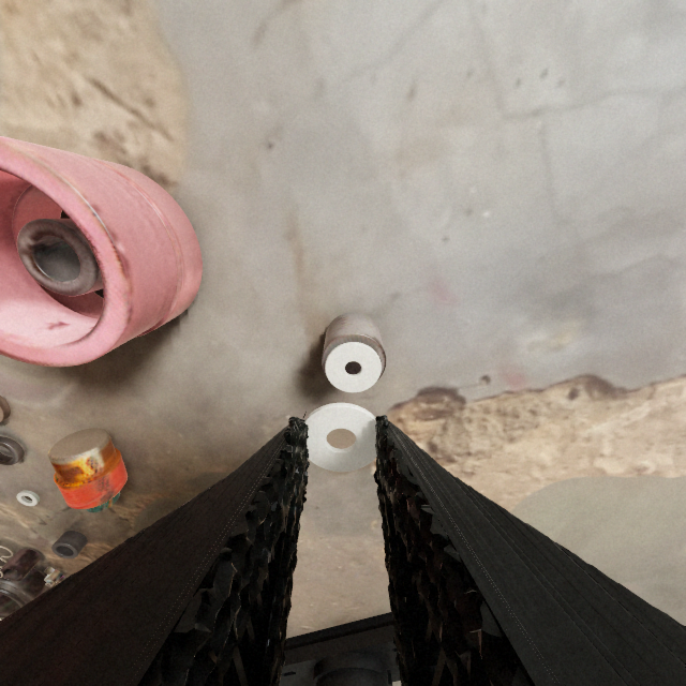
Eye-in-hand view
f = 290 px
Tell me the distance from the camera to the white washer @ (364, 427). Reply in plain English.
=> It's 8.5 cm away.
how much farther is the brownish-grey bushing @ (339, 334) compared to the surface at (107, 294)
Reply in plain English.
=> Roughly 2.9 cm.
Find the distance between the surface at (41, 348) and the camera. Reply in plain English.
=> Approximately 9.9 cm.
How far is the pink hollow cylinder @ (99, 213) from where the picture was taken? Reply in plain English.
=> The depth is 8.2 cm.
What's the distance from my viewpoint to the surface at (9, 684)? Reply in plain English.
=> About 2.1 cm.
How much distance separates the camera from the surface at (554, 561)? Reply in plain English.
=> 3.2 cm, roughly.
When you look at this picture and think about how far things are from the camera, which would you say is nearer, the surface at (41, 173) or the surface at (364, 679)? Reply in plain English.
=> Going with the surface at (41, 173).
Roughly how far is the white washer @ (364, 427) from the pink hollow cylinder @ (99, 213) in the actual scene? Reply in plain English.
=> It's about 9.8 cm.
